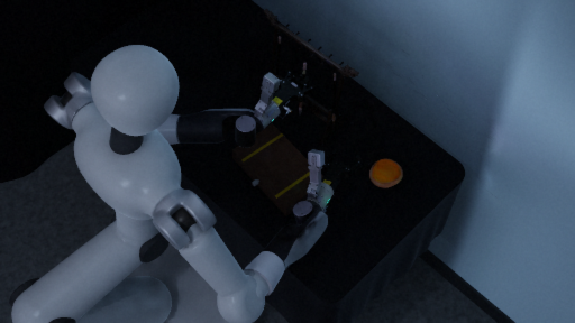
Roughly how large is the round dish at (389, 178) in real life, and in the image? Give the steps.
Real size ≈ 9.4 cm
Edge pixels: (375, 162), (396, 183)
Size in the image = √((396 - 375)² + (183 - 162)²) = 30 px
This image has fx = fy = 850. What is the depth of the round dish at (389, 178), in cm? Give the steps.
Depth = focal length × real size / size in the image = 850 × 9.4 / 30 = 266.3 cm
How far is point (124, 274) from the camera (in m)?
2.361
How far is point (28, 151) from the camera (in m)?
3.287
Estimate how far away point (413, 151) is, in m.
2.672
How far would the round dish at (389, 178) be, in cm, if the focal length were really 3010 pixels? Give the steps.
Depth = focal length × real size / size in the image = 3010 × 9.4 / 30 = 943.1 cm
